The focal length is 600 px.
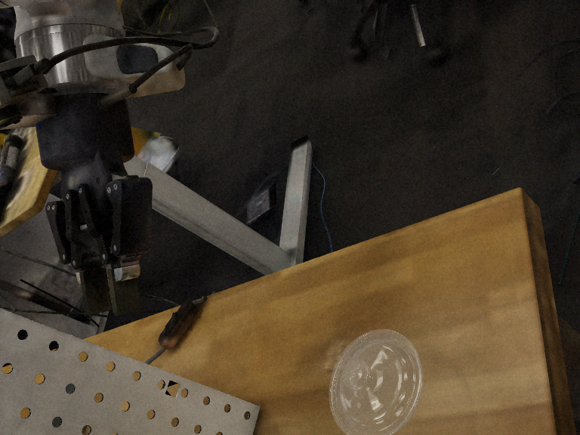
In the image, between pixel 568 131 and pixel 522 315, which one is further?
pixel 568 131

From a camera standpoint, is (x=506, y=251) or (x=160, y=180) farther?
(x=160, y=180)

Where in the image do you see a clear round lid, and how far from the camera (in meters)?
(372, 363), 0.492 meters

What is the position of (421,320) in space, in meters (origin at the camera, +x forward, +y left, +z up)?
(0.504, -0.111, -0.087)

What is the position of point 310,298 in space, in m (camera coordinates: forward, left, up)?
(0.609, -0.021, -0.083)

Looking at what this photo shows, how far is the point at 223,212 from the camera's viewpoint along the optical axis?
5.283 feet

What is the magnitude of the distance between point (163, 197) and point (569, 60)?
105.1cm

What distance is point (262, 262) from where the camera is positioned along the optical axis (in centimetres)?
166.9

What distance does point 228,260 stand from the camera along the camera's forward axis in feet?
6.836

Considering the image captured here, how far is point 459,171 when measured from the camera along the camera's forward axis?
154.8 cm

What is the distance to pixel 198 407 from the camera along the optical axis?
1.756 ft

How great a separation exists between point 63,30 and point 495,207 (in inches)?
14.75

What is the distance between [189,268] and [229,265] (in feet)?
0.801

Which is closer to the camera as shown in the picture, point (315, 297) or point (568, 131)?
point (315, 297)

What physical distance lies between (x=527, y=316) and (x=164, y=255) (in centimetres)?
208.7

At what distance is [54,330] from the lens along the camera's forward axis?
0.457 metres

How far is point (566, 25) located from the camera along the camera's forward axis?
1530 mm

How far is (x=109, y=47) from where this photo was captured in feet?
1.528
